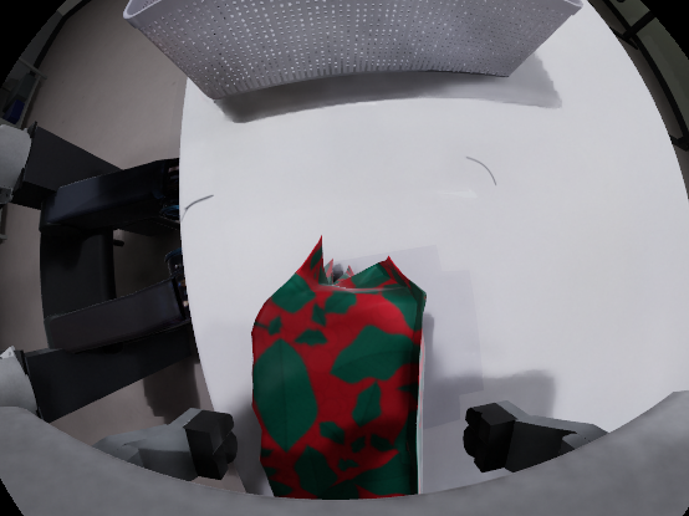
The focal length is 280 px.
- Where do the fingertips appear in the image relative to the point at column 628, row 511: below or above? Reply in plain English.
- The fingertips appear above the point at column 628, row 511 in the image.
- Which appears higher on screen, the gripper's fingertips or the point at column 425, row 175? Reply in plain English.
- In the image, the point at column 425, row 175 appears higher than the gripper's fingertips.
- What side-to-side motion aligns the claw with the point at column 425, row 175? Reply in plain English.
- The lateral shift required before the jaws line up with the point at column 425, row 175 is 0.061 meters to the right.
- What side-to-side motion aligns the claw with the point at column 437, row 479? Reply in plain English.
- The lateral shift required before the jaws line up with the point at column 437, row 479 is 0.081 meters to the right.
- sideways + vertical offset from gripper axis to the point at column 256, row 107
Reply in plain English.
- The alignment correction needed for the point at column 256, row 107 in the tool frame is 0.079 meters to the left and 0.203 meters up.
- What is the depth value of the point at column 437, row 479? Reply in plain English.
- Relative to the camera, the point at column 437, row 479 sits at a depth of 0.202 meters.
